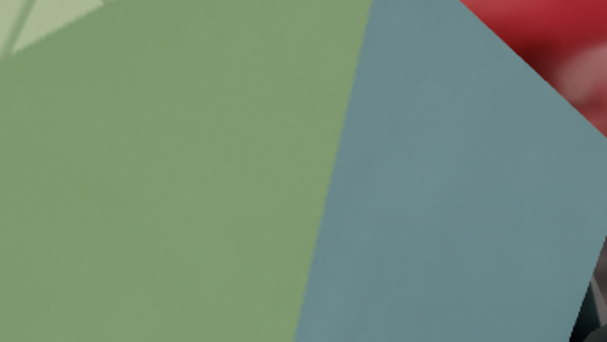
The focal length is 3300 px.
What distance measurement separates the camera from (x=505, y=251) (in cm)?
33.7

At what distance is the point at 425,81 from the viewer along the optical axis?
0.33 meters

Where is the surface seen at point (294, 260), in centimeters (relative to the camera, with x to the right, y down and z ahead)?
(-0.1, 0.9, 31.8)

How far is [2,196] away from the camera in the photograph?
0.30m

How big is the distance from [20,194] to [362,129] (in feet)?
0.14

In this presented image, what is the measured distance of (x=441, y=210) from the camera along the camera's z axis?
0.33 m

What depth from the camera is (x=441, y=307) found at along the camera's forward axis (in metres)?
0.33

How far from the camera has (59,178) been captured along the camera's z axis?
0.30m

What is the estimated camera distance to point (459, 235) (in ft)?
1.09

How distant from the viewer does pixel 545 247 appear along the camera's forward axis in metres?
0.34

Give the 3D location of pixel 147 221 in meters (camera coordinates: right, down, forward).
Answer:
(-0.015, 0.005, 0.307)

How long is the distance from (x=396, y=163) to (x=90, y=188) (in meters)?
0.04

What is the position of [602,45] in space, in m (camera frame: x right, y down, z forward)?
(0.033, -0.014, 0.363)

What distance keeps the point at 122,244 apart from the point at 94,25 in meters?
0.02

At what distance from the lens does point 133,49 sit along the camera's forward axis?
0.31m
